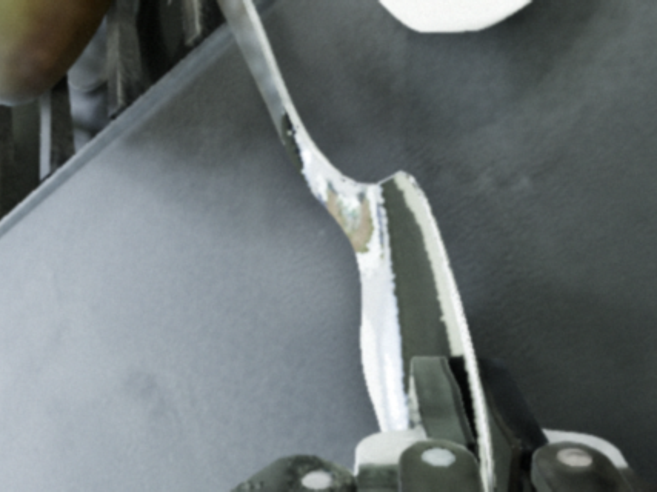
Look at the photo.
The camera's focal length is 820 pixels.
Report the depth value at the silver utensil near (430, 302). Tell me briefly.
The camera sees the silver utensil near (430, 302) at a depth of 17.5 cm.
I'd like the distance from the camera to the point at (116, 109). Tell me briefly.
The estimated depth of the point at (116, 109) from the camera is 36.6 cm.
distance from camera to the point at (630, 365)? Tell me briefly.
Looking through the camera, the point at (630, 365) is about 18.0 cm away.
